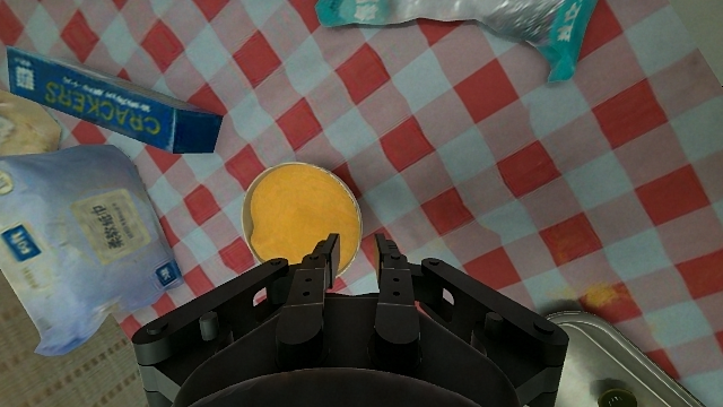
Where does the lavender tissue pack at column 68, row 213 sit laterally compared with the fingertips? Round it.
Left 34 cm.
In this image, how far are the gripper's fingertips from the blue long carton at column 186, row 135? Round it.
23 cm.
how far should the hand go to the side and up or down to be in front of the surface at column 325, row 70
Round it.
Left 3 cm, up 15 cm.
